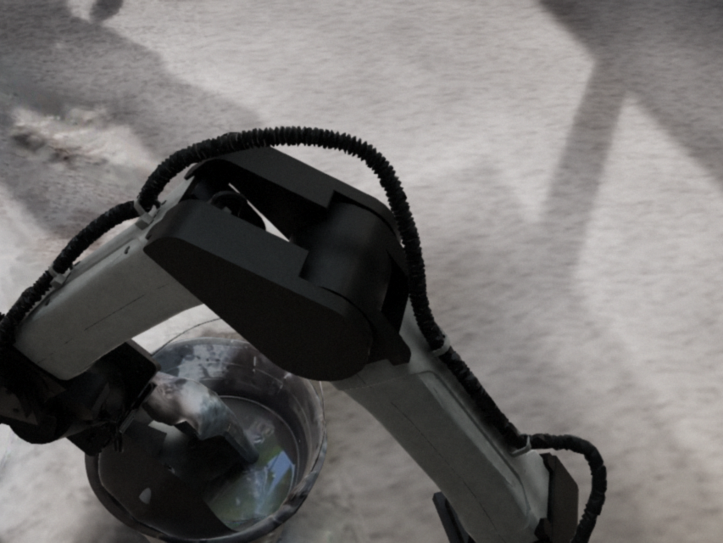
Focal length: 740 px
**Question:** Which of the two, the spot at (92, 84) or the spot at (373, 478), is further from the camera?
**Answer:** The spot at (92, 84) sits farther back.

**Question:** Say whether the spot at (698, 493) sits closer to the lens than the spot at (23, 73) does.
**Answer:** Yes

**Question:** Nearer to camera: the spot at (0, 216), or the spot at (526, 46)?
**Answer:** The spot at (0, 216), it seems.

**Question:** 0.7 metres — is the spot at (692, 526) closer than that to the camera?
**Answer:** No

**Question:** Quick check: how far is the spot at (0, 216) from the spot at (23, 73)? Round it.
**Answer:** approx 0.5 metres

